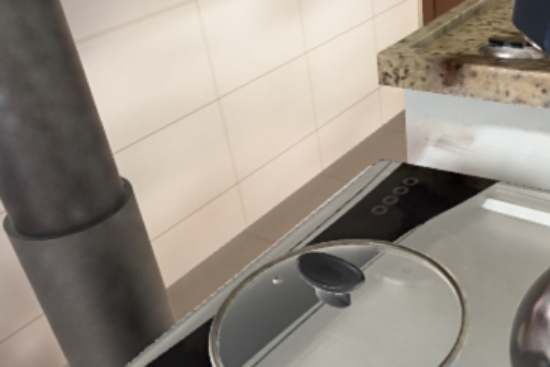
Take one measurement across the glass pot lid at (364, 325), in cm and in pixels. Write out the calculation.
True span ≈ 19.8 cm
Opposite edges: (212, 364), (467, 300)
Span in the image = √((467 − 212)² + (364 − 300)²) = 263 px
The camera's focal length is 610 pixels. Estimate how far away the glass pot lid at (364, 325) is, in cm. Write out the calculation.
Distance from the camera = focal length × true span / span in the image = 610 × 19.8 / 263 = 45.9 cm
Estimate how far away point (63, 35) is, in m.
0.65
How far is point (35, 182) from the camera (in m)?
0.67
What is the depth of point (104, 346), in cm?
78.9
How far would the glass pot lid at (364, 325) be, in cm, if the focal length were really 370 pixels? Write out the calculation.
Distance from the camera = focal length × true span / span in the image = 370 × 19.8 / 263 = 27.9 cm
